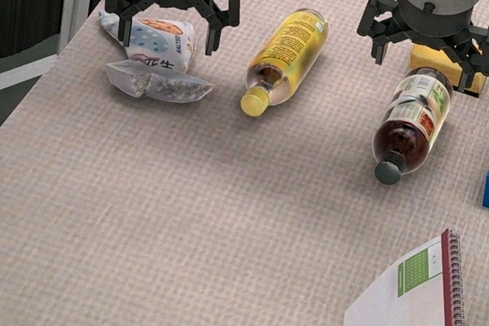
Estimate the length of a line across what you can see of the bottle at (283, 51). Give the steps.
Physical size ≈ 5.7 cm
Edge pixels: (268, 40), (309, 69)
Size in the image = √((309 - 268)² + (69 - 40)²) = 50 px
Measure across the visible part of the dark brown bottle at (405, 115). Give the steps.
Physical size ≈ 6.2 cm
Edge pixels: (387, 107), (439, 131)
Size in the image = √((439 - 387)² + (131 - 107)²) = 57 px
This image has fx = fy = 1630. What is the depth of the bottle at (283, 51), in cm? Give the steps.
Depth = focal length × physical size / size in the image = 1630 × 5.7 / 50 = 185.8 cm
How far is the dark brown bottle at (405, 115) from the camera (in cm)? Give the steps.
Depth = focal length × physical size / size in the image = 1630 × 6.2 / 57 = 177.3 cm
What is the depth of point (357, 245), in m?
1.67
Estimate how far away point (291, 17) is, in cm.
191.1
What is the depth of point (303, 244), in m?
1.65
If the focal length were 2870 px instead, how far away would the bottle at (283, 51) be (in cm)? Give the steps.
Depth = focal length × physical size / size in the image = 2870 × 5.7 / 50 = 327.2 cm
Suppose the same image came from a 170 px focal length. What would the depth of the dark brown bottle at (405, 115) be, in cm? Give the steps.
Depth = focal length × physical size / size in the image = 170 × 6.2 / 57 = 18.5 cm
